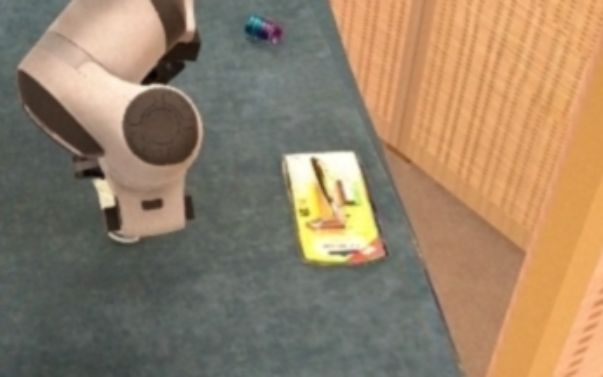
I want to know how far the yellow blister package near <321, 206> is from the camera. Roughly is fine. Roughly 5ft.
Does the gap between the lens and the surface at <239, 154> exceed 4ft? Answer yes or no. Yes.
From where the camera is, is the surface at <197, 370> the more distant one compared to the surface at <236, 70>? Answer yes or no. No.
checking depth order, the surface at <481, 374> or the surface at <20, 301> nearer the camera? The surface at <20, 301>.
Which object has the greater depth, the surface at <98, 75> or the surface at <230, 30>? The surface at <230, 30>.
